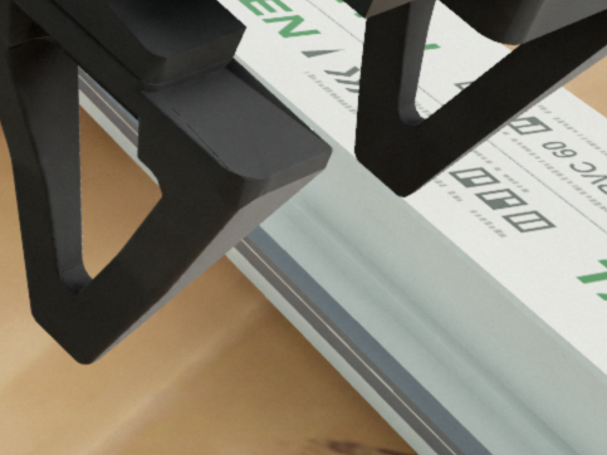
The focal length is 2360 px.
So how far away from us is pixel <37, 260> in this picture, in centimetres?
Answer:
39.7
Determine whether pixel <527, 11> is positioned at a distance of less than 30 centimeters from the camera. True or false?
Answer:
False
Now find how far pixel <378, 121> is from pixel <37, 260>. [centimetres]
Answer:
9.5
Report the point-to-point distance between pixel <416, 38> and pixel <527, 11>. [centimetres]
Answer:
8.3
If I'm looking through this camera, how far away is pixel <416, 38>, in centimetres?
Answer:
46.0
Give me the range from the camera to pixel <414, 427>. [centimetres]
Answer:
54.0
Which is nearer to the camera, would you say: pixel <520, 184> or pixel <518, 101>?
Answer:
pixel <518, 101>
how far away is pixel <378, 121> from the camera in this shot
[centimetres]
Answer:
46.6
